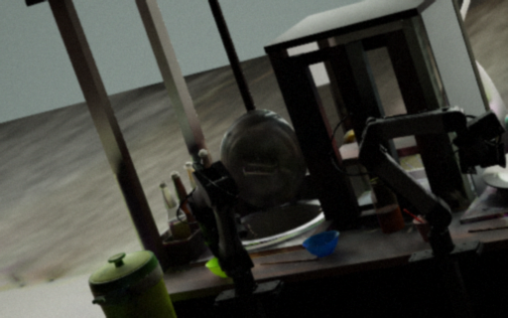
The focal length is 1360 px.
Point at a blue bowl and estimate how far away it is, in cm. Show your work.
Location: (325, 248)
Opposite edges: (308, 251), (338, 236)
Span in pixels = sqrt((338 - 308)^2 + (251 - 236)^2) = 34 px
Actual span ≈ 10.2 cm
Depth = focal length * actual span / span in pixels = 1360 * 10.2 / 34 = 408.0 cm
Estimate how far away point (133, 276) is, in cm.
419.6
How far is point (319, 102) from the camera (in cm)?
431.5
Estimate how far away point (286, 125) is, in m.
4.790
